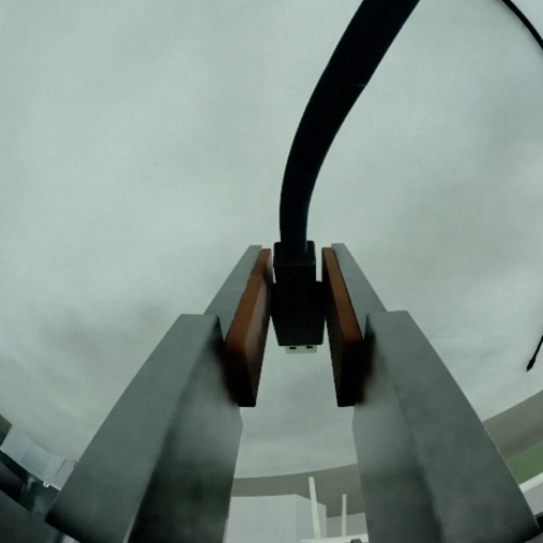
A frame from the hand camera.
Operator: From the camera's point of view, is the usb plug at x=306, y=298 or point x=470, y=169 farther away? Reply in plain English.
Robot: Of point x=470, y=169 and the usb plug at x=306, y=298, the one sitting further away is point x=470, y=169.
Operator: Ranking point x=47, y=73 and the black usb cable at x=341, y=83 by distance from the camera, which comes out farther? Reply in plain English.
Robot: As for point x=47, y=73 and the black usb cable at x=341, y=83, the farther away is point x=47, y=73.
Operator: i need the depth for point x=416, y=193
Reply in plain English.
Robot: Looking through the camera, point x=416, y=193 is about 20.1 centimeters away.
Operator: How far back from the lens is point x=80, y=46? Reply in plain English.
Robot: Measured from the camera, point x=80, y=46 is 15.1 centimeters away.
